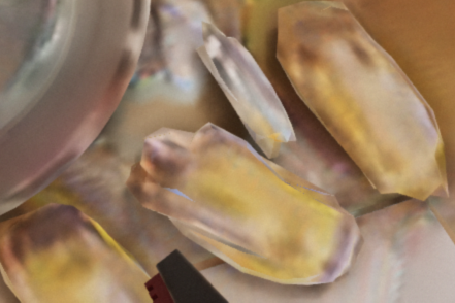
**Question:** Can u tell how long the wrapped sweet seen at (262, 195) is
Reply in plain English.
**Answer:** About 0.067 m.

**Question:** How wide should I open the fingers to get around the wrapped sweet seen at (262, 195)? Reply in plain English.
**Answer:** Around 0.031 m across.

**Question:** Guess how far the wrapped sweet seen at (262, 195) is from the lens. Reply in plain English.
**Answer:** Roughly 0.227 m from the viewpoint.

